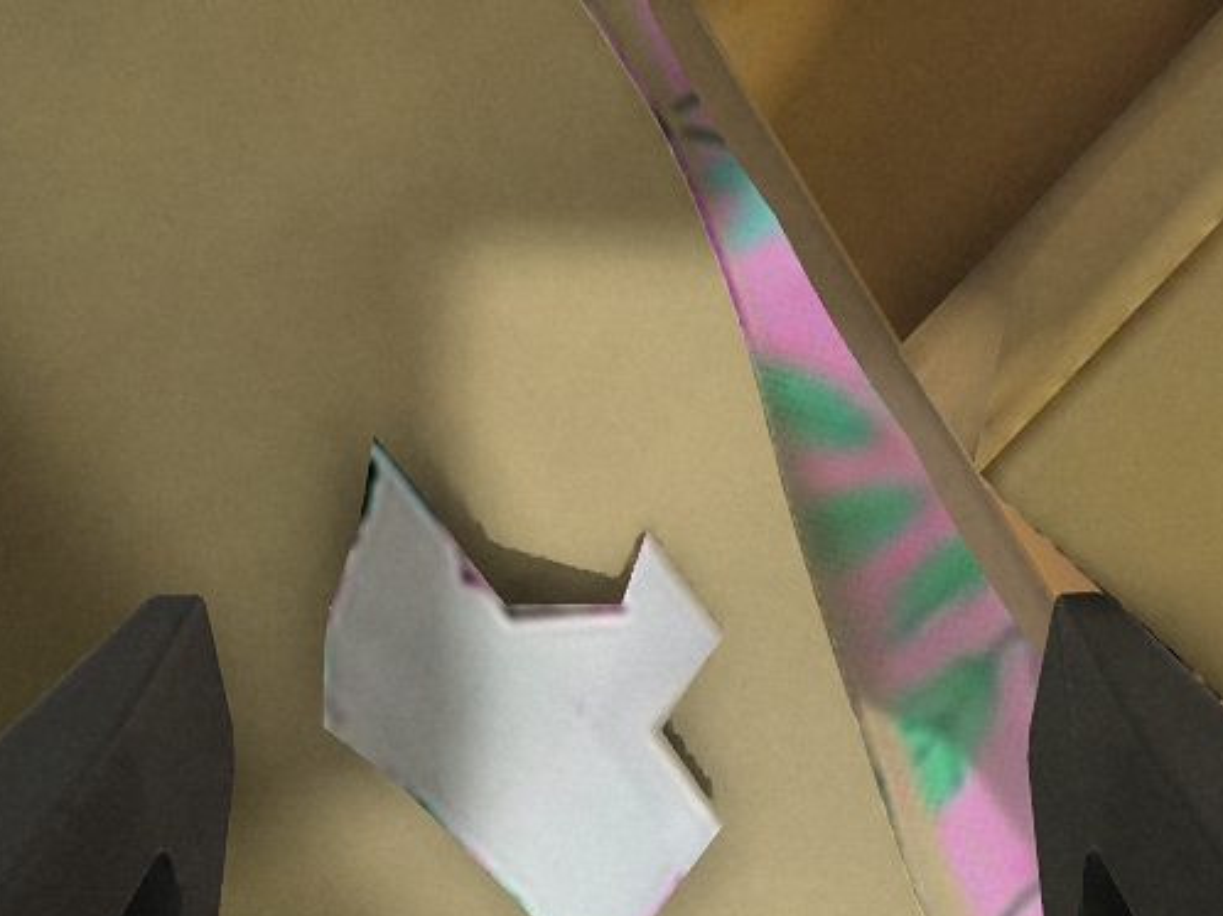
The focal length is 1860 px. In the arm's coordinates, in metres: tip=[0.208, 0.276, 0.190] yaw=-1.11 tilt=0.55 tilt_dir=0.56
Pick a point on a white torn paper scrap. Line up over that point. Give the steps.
White torn paper scrap: at (519, 764)
Going straight down, the gripper lands at: (704, 404)
Offset right in the picture ≈ -0.023 m
Offset up in the picture ≈ -0.046 m
Picture right, in the arm's axes = (cos(yaw), sin(yaw)) = (cos(-1.11), sin(-1.11)) = (0.445, -0.896)
Picture up, in the arm's axes = (-sin(yaw), cos(yaw)) = (0.896, 0.445)
Move = offset right · picture right + offset up · picture up = -0.023 · (0.445, -0.896) + (-0.046) · (0.896, 0.445) = (-0.051, 0.000) m
Goal = tip + move = (0.208, 0.276) + (-0.051, 0.000) = (0.157, 0.276) m
Distance to move = √((-0.051)² + 0.000²) = 0.051 m
Already lined up (within 0.02 m)? 0.051 ≥ 0.02, so no
